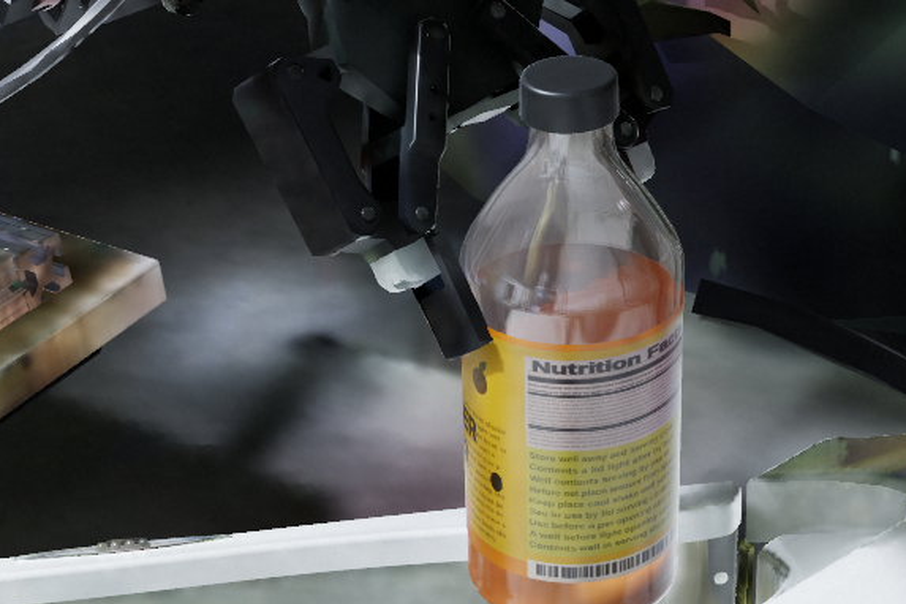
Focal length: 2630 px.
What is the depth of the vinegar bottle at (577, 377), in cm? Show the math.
True size ≈ 6.9 cm
Endpoints: (461, 381), (681, 375)
Size in the image = √((681 - 461)² + (381 - 375)²) = 220 px
Depth = focal length · true size / size in the image = 2630 · 6.9 / 220 = 82.5 cm
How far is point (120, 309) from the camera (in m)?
1.49
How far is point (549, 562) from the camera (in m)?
0.83
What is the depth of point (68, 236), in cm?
153.5
